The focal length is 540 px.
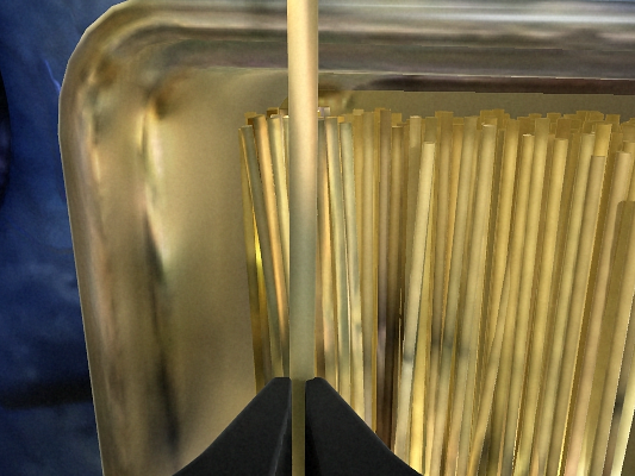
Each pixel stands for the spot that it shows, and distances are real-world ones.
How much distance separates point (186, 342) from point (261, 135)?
2.61 inches

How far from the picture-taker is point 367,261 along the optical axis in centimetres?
19.9

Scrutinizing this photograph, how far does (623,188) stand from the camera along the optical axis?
15.7 centimetres

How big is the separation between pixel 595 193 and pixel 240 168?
0.108m

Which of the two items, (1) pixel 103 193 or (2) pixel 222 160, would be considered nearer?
(1) pixel 103 193

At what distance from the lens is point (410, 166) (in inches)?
7.17

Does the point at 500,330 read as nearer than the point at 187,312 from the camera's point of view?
No

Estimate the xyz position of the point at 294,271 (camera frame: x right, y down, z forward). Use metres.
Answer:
(-0.003, 0.005, 0.074)

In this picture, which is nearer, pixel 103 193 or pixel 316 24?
pixel 316 24

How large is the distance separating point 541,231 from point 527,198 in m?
0.013

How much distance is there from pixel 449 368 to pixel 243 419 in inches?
5.94

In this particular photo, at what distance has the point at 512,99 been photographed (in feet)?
0.608

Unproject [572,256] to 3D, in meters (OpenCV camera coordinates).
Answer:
(0.078, 0.006, 0.170)

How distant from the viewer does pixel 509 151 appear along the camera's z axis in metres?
0.167

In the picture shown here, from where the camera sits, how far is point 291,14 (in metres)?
0.063

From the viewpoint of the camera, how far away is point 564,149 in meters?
0.161

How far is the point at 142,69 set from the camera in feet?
0.365
